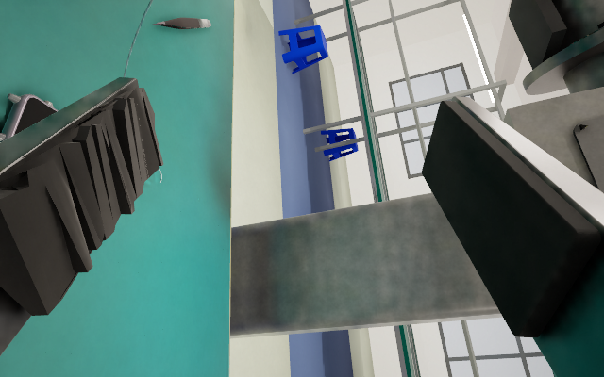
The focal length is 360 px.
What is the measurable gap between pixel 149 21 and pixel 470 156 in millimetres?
368

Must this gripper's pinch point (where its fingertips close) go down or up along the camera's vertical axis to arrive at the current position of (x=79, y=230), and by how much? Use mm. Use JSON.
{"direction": "down", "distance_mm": 20}

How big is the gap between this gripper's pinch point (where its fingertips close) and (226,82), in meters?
0.436

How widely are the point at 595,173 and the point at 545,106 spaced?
9.8 centimetres

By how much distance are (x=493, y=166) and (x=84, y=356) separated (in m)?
0.251

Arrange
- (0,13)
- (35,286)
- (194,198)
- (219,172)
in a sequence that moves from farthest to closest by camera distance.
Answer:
(219,172) > (194,198) > (0,13) > (35,286)

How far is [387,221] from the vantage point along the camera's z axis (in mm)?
452

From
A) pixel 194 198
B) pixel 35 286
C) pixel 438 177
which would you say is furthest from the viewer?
pixel 194 198

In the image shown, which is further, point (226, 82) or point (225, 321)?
point (226, 82)

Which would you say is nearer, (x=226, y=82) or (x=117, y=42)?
(x=117, y=42)

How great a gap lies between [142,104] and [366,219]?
408mm

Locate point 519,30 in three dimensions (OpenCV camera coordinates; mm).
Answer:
(343, -249, 566)

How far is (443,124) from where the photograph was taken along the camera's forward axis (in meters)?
0.078

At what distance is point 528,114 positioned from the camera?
0.436 m

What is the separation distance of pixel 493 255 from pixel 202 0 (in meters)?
0.508

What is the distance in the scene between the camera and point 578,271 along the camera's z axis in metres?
0.043

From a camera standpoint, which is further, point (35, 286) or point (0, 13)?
point (0, 13)

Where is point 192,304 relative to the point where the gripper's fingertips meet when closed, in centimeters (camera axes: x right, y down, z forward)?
(-9.8, 12.0, 24.3)

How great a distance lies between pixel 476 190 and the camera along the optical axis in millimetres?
63

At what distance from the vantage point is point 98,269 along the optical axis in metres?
0.239

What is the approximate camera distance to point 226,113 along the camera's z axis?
472 millimetres

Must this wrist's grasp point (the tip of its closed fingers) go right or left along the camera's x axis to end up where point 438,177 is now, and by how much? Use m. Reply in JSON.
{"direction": "right", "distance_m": 0.032}

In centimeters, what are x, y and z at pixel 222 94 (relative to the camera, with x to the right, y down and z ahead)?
(-10.4, -12.3, 46.9)

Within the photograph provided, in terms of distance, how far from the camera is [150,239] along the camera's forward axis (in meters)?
0.291

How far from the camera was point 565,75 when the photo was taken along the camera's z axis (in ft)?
1.692

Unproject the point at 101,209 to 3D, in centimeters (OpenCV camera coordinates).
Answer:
(-3.4, 0.4, 6.1)

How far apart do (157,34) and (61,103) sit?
153 millimetres
